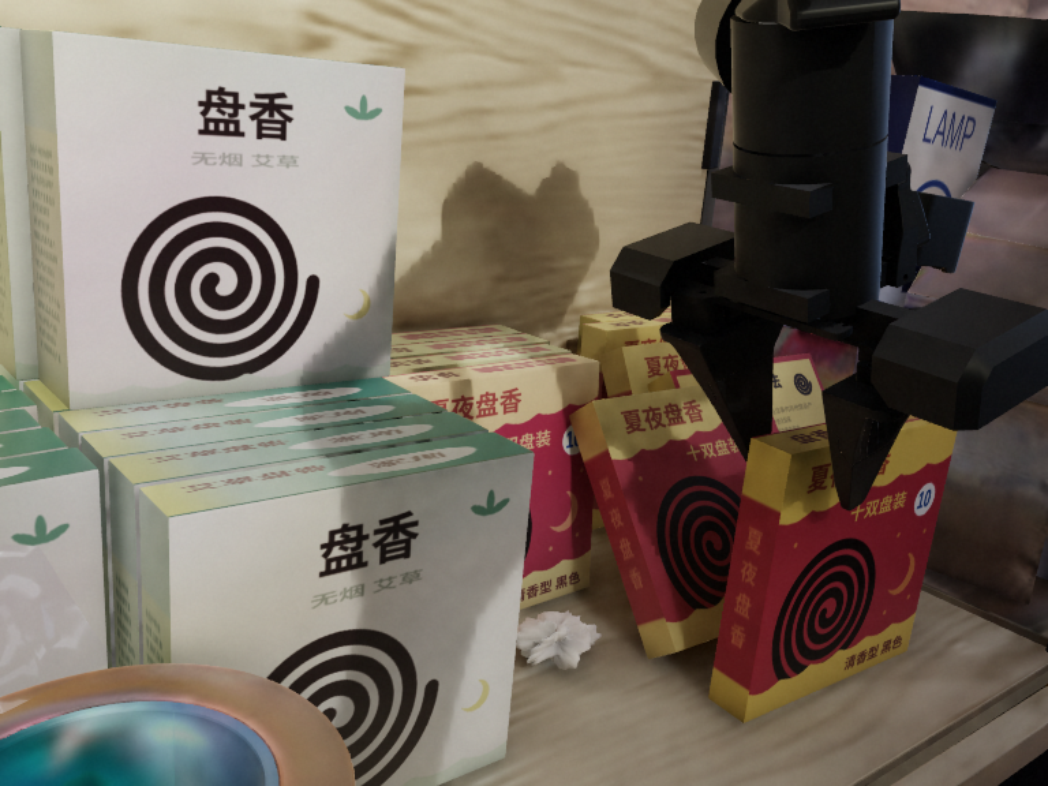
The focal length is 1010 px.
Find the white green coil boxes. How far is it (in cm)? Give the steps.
Position in the image: (183, 281)
Edge pixels: (30, 218), (396, 236)
Span in pixels = √((396 - 30)² + (236 - 218)²) = 366 px
Actual span ≈ 14.6 cm
Distance = focal length · actual span / span in pixels = 1010 · 14.6 / 366 = 40.3 cm
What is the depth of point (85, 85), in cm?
35.6
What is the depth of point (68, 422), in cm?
37.2
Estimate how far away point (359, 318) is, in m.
0.451
